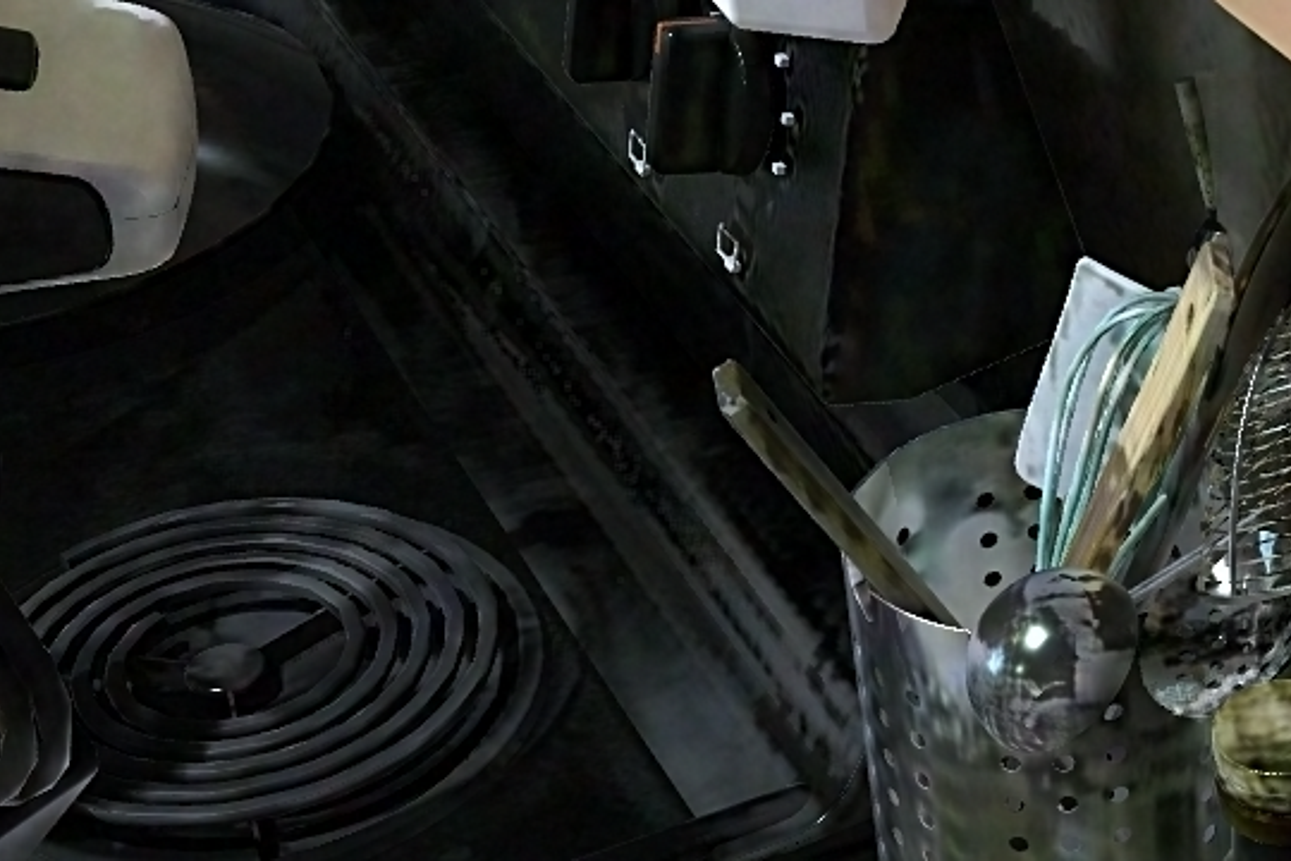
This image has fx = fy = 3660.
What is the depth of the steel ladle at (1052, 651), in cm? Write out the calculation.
Real size: about 5.4 cm
Endpoints: (982, 722), (1120, 583)
Size in pixels = sqrt((1120 - 982)^2 + (722 - 583)^2) = 196 px
Depth = focal length * real size / size in pixels = 3660 * 5.4 / 196 = 100.8 cm
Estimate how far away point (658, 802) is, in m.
1.233
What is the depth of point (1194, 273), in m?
1.020
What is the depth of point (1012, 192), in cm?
111.7
